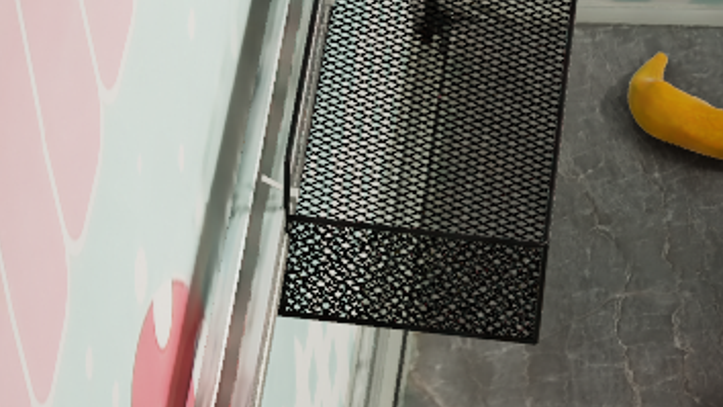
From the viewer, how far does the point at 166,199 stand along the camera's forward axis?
2032 millimetres

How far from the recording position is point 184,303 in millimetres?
2082

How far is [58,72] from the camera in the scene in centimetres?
178.9

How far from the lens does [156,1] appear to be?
2002 millimetres

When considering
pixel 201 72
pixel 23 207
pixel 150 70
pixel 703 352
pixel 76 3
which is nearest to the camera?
pixel 23 207

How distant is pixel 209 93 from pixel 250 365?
18.2cm

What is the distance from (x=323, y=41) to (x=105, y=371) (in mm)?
420

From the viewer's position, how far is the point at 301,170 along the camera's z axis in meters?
2.176

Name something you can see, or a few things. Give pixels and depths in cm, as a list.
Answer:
- black wire basket (380, 228): 211.9 cm
- large yellow banana (656, 109): 273.7 cm

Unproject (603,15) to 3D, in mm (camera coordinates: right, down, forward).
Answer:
(181, -141, 2861)

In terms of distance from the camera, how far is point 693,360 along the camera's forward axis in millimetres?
2598

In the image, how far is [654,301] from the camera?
8.664 ft

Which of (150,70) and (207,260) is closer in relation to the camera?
(150,70)

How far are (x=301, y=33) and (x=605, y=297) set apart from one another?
0.502 metres

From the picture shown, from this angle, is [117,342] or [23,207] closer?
[23,207]

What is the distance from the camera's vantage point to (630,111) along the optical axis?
278.2cm

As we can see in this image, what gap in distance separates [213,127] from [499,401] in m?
0.497

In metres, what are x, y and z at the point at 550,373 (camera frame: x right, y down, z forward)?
(0.128, 0.115, 2.599)
